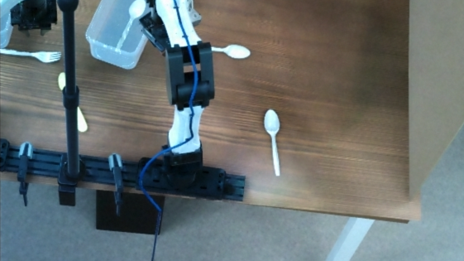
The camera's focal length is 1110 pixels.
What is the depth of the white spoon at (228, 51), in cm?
281.0
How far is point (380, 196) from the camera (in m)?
2.698
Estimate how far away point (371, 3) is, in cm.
295.0
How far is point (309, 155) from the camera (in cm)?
271.6
